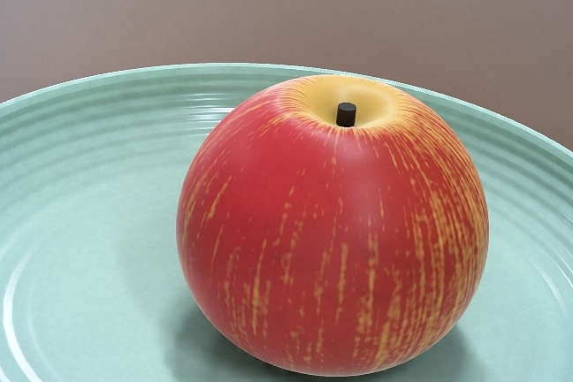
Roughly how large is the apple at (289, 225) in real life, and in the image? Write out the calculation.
Real size ≈ 7.2 cm
Edge pixels: (175, 225), (488, 225)
Apparent size = 488 − 175 = 313 px
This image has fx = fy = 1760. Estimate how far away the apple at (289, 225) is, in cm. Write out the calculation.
Depth = focal length × real size / apparent size = 1760 × 7.2 / 313 = 40.5 cm
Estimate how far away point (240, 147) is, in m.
0.40
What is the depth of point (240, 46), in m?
0.58
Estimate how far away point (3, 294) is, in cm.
43.5
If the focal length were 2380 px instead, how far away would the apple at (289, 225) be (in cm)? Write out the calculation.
Depth = focal length × real size / apparent size = 2380 × 7.2 / 313 = 54.7 cm
